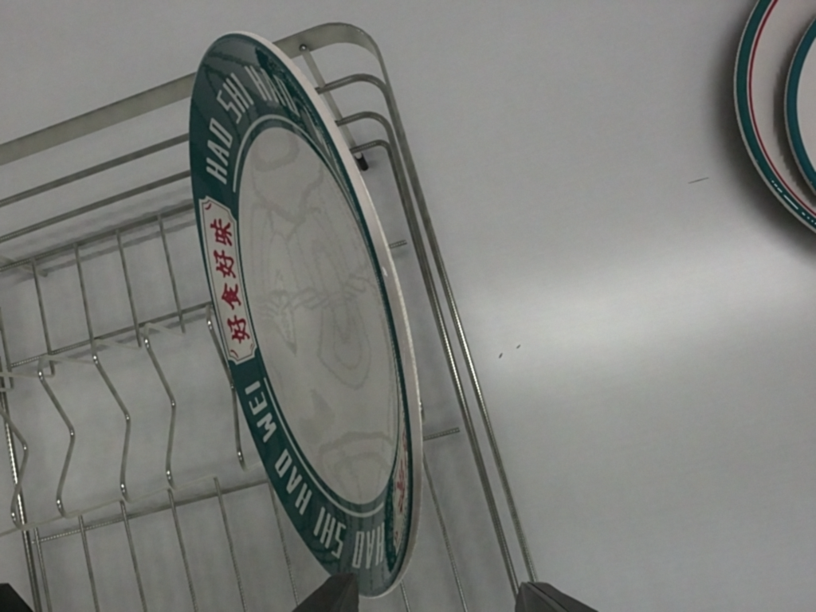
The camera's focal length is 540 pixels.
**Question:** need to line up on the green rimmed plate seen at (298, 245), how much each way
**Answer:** left by 4.4 centimetres, up by 4.2 centimetres

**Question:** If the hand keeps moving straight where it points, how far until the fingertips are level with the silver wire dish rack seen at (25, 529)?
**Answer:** 11.0 centimetres

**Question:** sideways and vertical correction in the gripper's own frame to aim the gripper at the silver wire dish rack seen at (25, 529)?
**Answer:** left by 19.1 centimetres, down by 10.6 centimetres

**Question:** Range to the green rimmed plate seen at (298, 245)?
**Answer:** 18.5 centimetres

